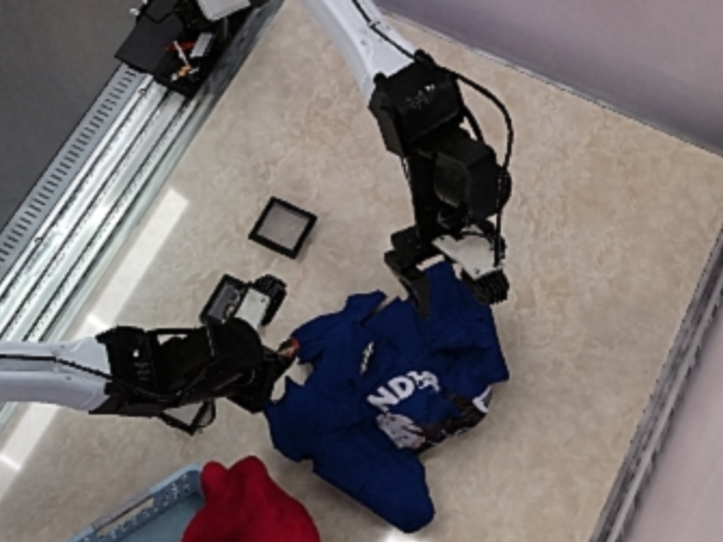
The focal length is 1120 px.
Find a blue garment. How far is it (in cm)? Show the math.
Position in the image: (449, 389)
Endpoints: (297, 328), (476, 425)
Size in the image = √((476 - 297)² + (425 - 328)²) = 204 px
Actual size ≈ 25.5 cm
Distance from the camera = focal length × actual size / size in the image = 1120 × 25.5 / 204 = 140.0 cm
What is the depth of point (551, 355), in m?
1.436
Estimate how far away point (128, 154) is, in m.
1.577
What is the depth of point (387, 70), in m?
1.152
